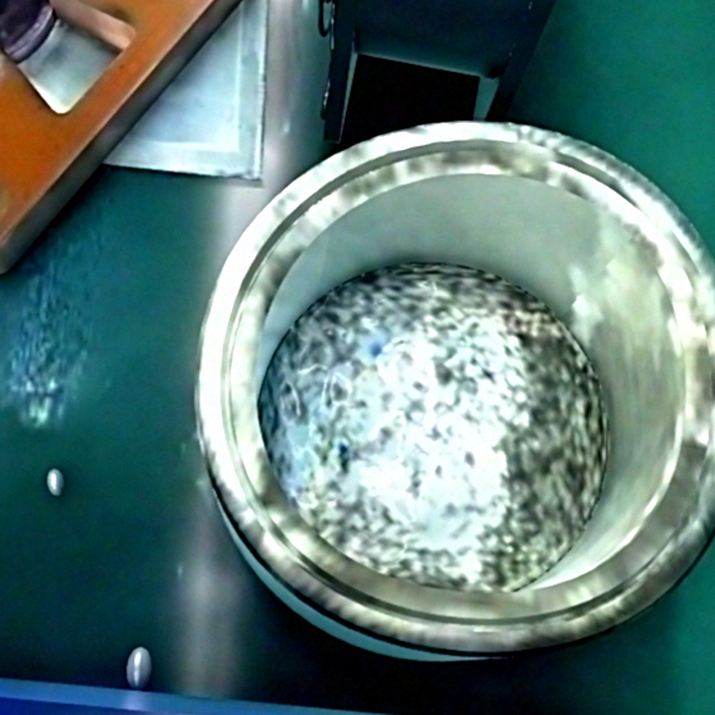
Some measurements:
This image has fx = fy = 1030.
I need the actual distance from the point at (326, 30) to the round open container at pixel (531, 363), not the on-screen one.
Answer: 8.9 cm.
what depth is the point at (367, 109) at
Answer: 26.2 cm.
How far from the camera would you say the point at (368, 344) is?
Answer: 23.5 cm.
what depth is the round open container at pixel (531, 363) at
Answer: 23.9 cm.
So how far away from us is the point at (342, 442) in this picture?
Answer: 22.7 cm.
